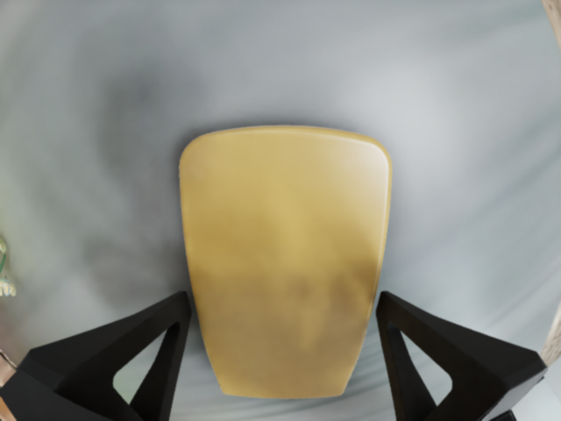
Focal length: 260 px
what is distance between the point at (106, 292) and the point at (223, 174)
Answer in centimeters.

11.5cm.

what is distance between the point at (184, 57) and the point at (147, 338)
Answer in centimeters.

10.2cm.

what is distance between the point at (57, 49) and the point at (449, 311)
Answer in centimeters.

26.3cm.

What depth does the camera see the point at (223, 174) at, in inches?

3.2in.

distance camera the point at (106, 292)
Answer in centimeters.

12.4cm.

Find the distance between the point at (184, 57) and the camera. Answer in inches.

3.2in.

